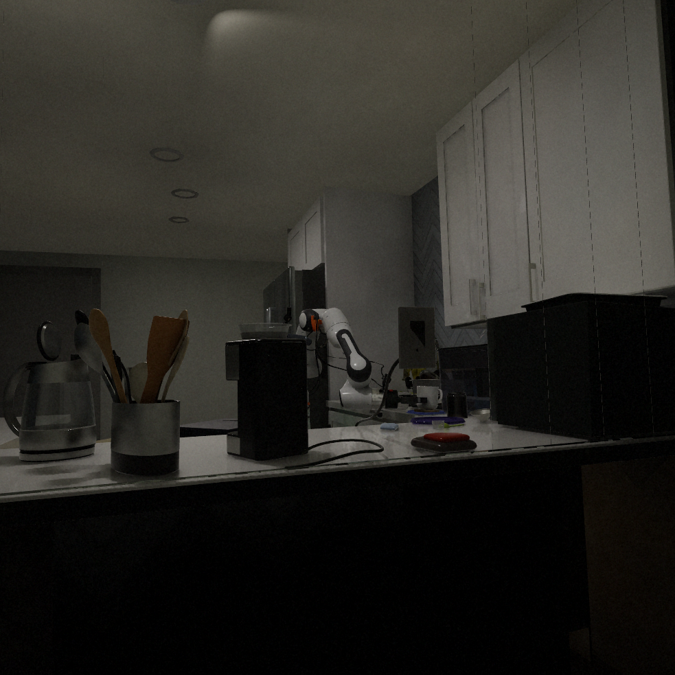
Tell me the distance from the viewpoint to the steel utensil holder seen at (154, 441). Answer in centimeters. ~90.6 cm
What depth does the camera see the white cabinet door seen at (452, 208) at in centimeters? ~226.5 cm
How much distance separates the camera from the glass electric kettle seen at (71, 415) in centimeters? ~112.3 cm
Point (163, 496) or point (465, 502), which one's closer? point (163, 496)
